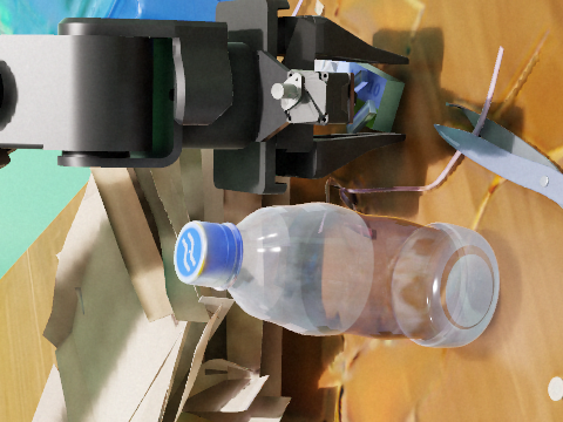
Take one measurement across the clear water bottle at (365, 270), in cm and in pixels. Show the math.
Physical size ≈ 6.0 cm
Endpoints: (357, 336), (373, 215)
Size in pixels = √((373 - 357)² + (336 - 215)²) = 122 px
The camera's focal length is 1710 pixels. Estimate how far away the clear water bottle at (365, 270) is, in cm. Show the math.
Depth = focal length × physical size / size in pixels = 1710 × 6.0 / 122 = 84.1 cm
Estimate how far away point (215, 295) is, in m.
1.01
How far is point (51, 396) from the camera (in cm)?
127.7
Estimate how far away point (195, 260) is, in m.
0.79
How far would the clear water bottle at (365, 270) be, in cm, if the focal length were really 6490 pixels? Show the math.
Depth = focal length × physical size / size in pixels = 6490 × 6.0 / 122 = 319.2 cm
